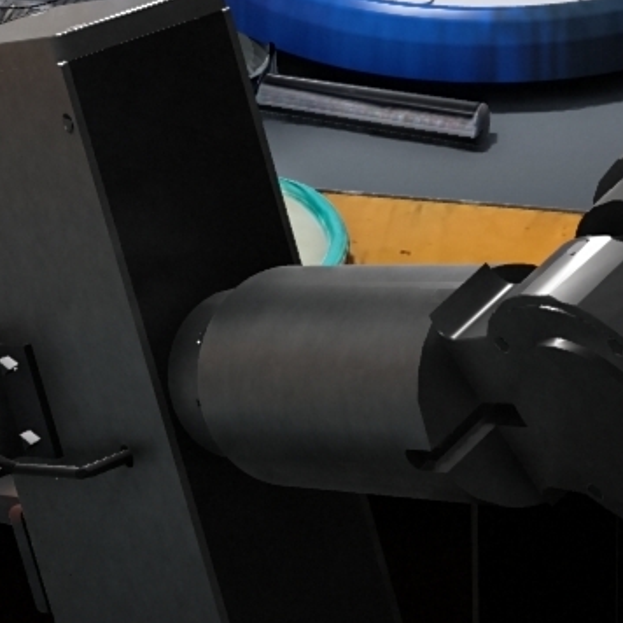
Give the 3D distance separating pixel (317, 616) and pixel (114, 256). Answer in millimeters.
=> 94 millimeters
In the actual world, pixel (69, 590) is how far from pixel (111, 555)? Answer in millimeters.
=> 29 millimeters
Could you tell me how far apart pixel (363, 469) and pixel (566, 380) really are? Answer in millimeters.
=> 70 millimeters
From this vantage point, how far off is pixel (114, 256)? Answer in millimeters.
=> 729 millimeters
